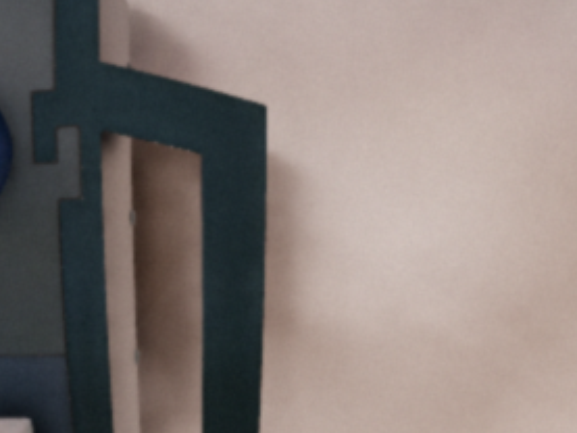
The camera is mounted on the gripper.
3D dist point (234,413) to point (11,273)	6.4 cm
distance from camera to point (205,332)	13.7 cm
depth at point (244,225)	13.6 cm
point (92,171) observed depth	12.8 cm
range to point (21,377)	13.1 cm
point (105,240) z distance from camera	13.3 cm
